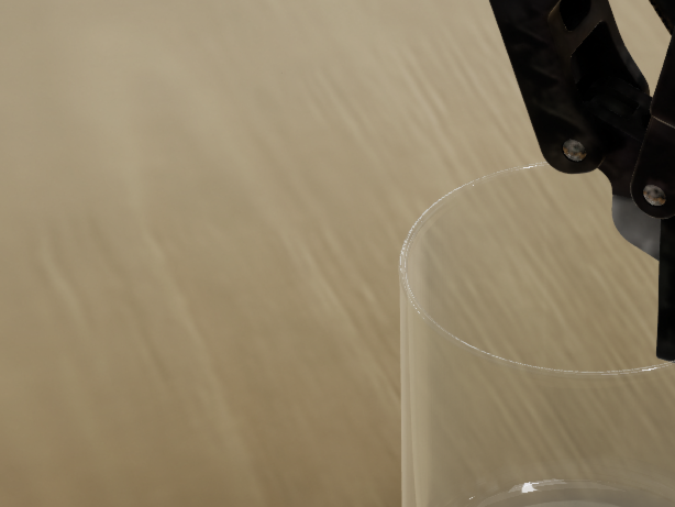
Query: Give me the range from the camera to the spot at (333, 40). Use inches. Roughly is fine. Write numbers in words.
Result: forty-eight inches
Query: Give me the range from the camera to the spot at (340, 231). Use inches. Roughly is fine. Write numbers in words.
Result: forty-five inches
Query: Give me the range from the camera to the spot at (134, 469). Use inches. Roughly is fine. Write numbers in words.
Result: forty-two inches
